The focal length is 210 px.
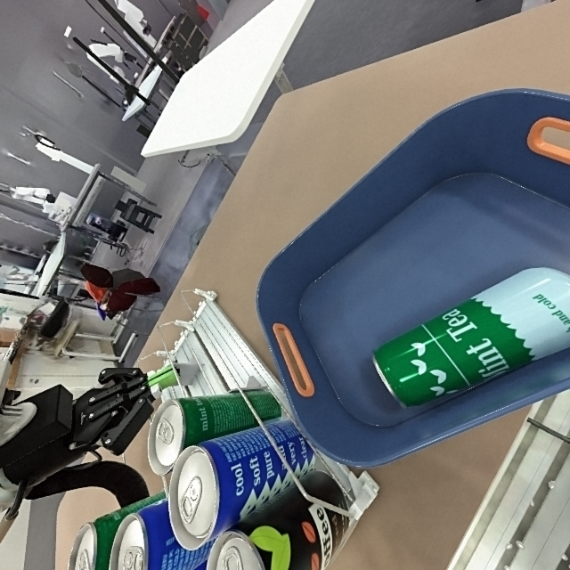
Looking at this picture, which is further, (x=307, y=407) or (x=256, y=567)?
(x=307, y=407)

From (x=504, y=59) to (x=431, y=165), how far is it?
0.182m

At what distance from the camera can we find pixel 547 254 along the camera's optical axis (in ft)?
0.577

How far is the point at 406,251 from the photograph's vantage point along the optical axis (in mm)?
241

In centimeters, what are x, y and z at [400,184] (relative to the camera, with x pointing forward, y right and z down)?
(23.0, 12.4, -10.7)

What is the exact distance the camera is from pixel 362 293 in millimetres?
256

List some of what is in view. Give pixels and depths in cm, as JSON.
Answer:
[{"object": "green can", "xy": [540, 314], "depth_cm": 13.2}, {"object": "white beverage can dispenser", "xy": [242, 361], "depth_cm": 33.1}, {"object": "blue beverage can", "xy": [225, 477], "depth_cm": 14.0}]

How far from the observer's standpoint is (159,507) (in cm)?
17.7

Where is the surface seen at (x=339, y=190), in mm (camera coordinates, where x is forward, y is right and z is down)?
(340, 87, -150)

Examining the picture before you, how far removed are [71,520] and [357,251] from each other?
85.9cm

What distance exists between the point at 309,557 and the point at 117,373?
12.83 inches

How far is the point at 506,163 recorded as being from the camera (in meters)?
0.199

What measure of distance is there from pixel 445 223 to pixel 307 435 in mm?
245

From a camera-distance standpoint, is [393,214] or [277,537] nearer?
[277,537]

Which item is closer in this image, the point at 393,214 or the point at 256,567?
the point at 256,567

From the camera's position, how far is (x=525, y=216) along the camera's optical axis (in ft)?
0.628

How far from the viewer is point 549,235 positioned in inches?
7.03

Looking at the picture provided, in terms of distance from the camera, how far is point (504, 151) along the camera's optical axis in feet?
0.632
